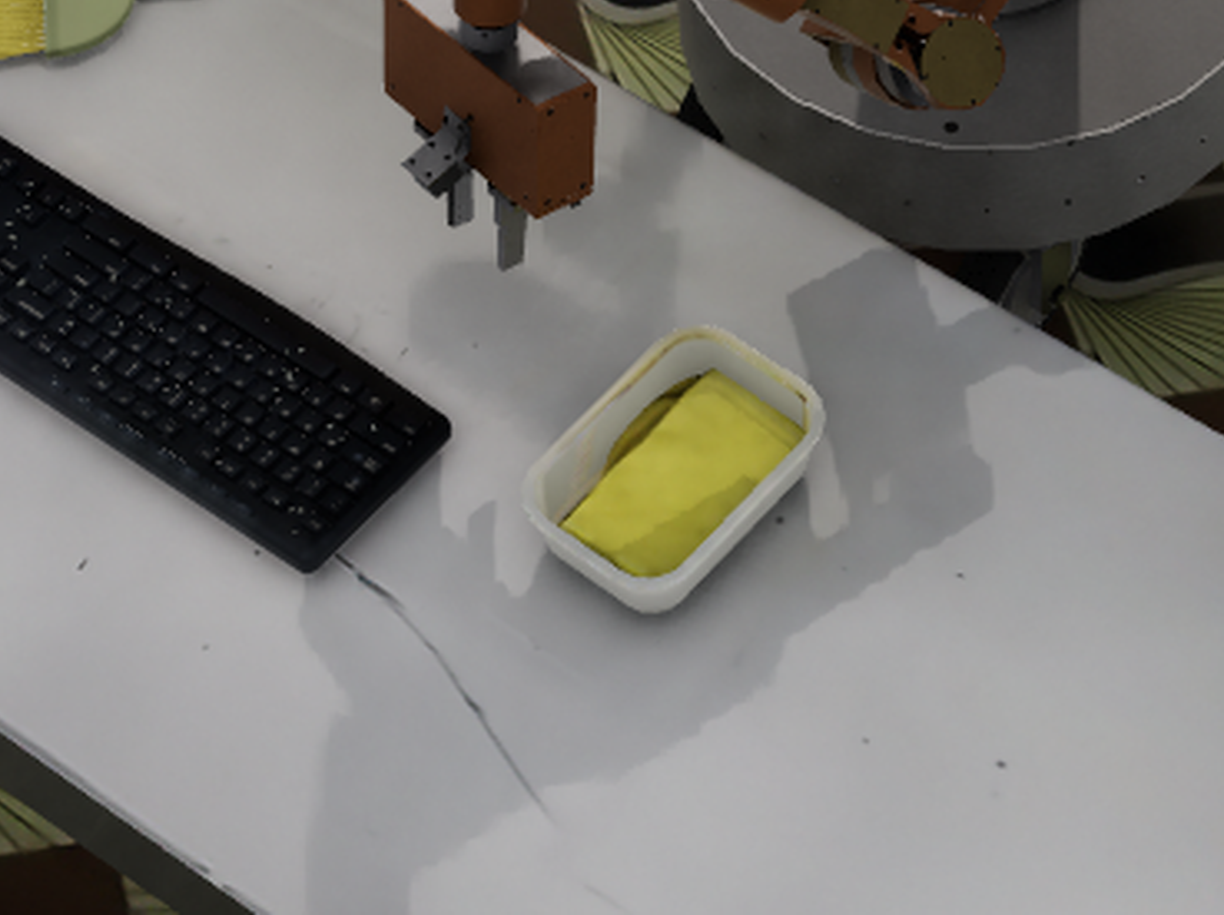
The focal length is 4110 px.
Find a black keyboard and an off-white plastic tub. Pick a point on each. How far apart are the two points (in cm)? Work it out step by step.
Black keyboard: pixel (204, 429), depth ≈ 258.5 cm
Off-white plastic tub: pixel (545, 495), depth ≈ 252.9 cm
Offset in the image plane ≈ 22.0 cm
Depth offset = 258.5 − 252.9 = 5.6 cm
Distance = √(offset in the image plane² + depth offset²) = √(22.0² + 5.6²) = 22.7 cm
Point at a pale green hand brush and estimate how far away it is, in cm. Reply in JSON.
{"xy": [8, 11], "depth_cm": 281.1}
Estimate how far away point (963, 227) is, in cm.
347.8
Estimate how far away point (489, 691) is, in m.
2.49
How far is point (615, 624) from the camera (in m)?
2.51
